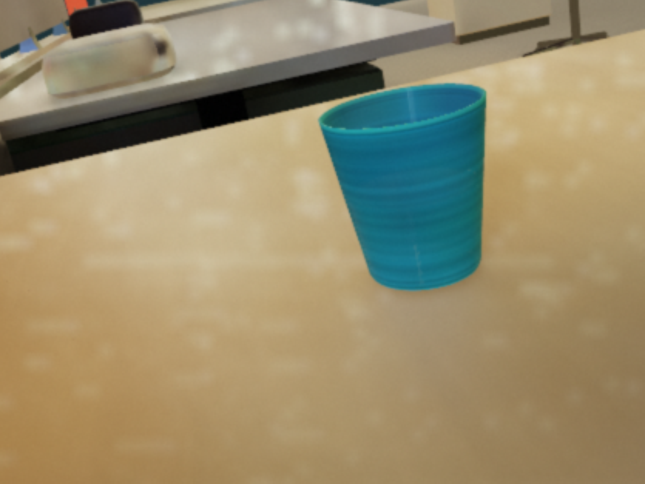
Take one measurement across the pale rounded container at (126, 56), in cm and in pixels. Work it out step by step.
Actual size ≈ 20.7 cm
Opposite edges: (43, 75), (174, 46)
Apparent size = √((174 - 43)² + (75 - 46)²) = 134 px
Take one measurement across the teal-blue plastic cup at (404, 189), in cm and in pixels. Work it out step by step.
Actual size ≈ 6.4 cm
Opposite edges: (345, 202), (484, 174)
Apparent size = √((484 - 345)² + (202 - 174)²) = 142 px
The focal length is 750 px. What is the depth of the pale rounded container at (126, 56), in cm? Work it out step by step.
Distance from the camera = focal length × actual size / apparent size = 750 × 20.7 / 134 = 115.9 cm
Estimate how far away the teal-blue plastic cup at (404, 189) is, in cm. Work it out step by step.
Distance from the camera = focal length × actual size / apparent size = 750 × 6.4 / 142 = 33.8 cm
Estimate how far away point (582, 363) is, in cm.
27.1
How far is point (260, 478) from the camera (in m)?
0.247
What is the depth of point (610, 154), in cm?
47.0
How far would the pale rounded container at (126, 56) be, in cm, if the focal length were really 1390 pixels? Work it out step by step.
Distance from the camera = focal length × actual size / apparent size = 1390 × 20.7 / 134 = 214.7 cm
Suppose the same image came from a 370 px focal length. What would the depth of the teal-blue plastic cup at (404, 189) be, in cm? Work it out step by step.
Distance from the camera = focal length × actual size / apparent size = 370 × 6.4 / 142 = 16.7 cm
